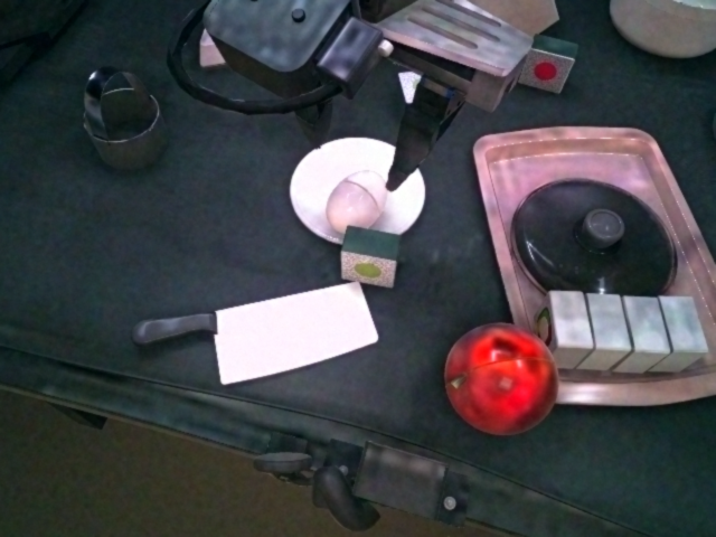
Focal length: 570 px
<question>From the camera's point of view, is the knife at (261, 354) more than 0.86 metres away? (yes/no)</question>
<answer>No</answer>
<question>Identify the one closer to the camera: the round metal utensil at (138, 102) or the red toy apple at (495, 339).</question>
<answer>The red toy apple</answer>
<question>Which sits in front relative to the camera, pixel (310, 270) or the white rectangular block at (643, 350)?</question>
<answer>The white rectangular block at (643, 350)</answer>
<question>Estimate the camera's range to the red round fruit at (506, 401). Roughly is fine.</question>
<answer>About 0.30 metres</answer>
